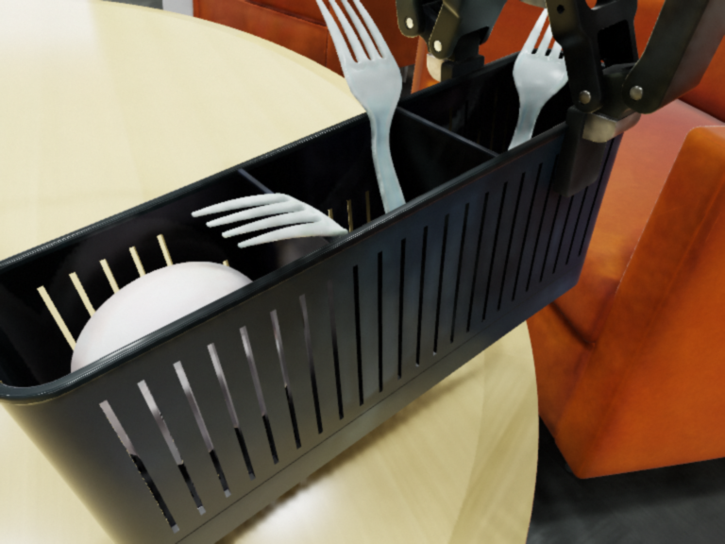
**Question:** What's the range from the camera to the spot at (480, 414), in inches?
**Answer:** 12.2 inches

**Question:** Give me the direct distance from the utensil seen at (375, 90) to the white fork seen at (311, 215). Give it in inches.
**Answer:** 3.2 inches

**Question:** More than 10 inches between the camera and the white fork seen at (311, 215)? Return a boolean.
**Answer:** false

